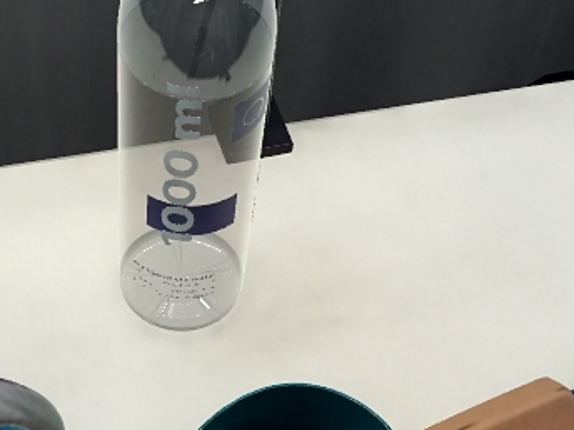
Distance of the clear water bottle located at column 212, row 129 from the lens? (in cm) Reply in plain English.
The distance from the camera to the clear water bottle located at column 212, row 129 is 61.0 cm.

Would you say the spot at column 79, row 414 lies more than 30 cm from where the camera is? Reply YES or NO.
YES

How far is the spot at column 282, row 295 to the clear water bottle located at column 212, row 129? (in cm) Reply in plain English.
Between the spot at column 282, row 295 and the clear water bottle located at column 212, row 129, the distance is 19.3 cm.

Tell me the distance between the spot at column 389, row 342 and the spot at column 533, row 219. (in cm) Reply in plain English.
Straight-line distance, the spot at column 389, row 342 to the spot at column 533, row 219: 13.3 cm.

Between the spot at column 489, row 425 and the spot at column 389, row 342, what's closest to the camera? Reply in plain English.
Depth-wise, of the spot at column 489, row 425 and the spot at column 389, row 342, the nearer is the spot at column 489, row 425.

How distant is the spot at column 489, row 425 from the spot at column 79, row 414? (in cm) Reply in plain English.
Measured point to point, the spot at column 79, row 414 and the spot at column 489, row 425 are 24.2 cm apart.

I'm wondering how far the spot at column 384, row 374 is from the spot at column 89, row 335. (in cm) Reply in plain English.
A string stretched from the spot at column 89, row 335 to the spot at column 384, row 374 would measure 16.8 cm.

